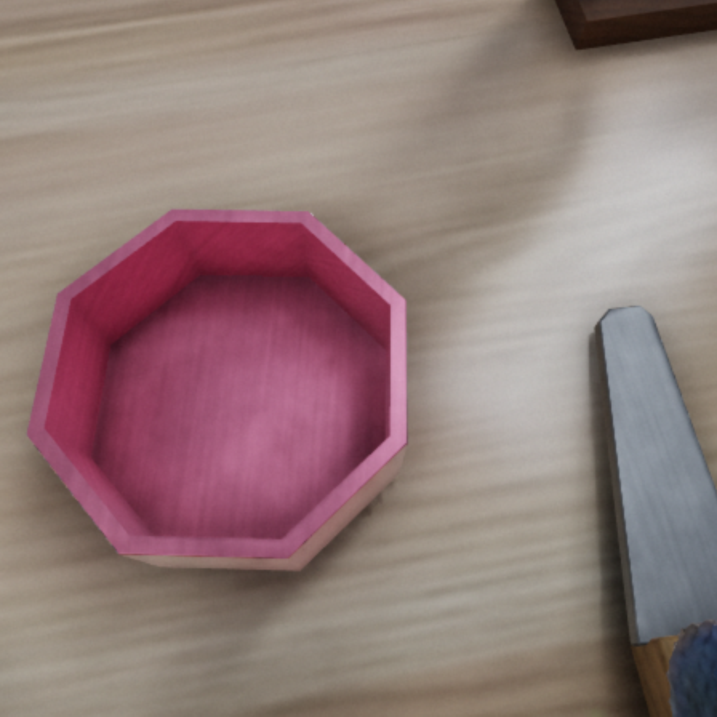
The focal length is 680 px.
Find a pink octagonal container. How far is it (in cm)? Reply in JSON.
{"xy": [293, 396], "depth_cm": 14.3}
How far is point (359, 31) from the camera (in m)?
0.19
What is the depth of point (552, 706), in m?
0.12
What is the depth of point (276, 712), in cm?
12.3
